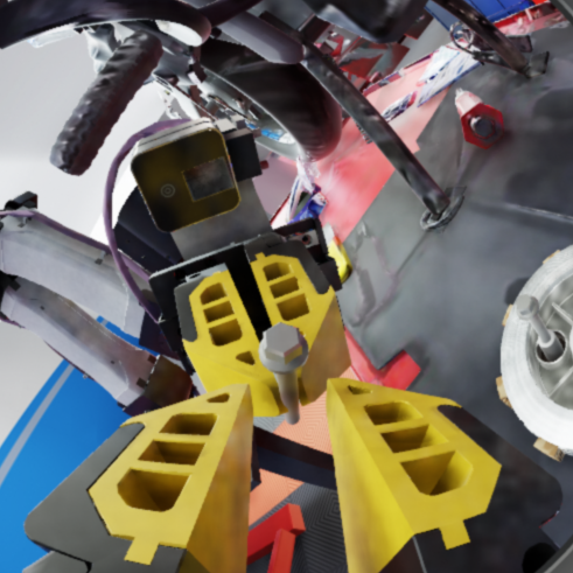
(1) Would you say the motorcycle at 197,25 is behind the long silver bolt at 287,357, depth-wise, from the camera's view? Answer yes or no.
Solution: Yes
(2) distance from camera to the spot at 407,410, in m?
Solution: 0.067 m
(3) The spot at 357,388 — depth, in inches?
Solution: 3.2 in
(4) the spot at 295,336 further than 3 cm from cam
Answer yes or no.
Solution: Yes
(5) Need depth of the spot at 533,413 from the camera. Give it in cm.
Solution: 10.9 cm
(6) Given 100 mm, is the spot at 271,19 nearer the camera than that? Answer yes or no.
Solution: No
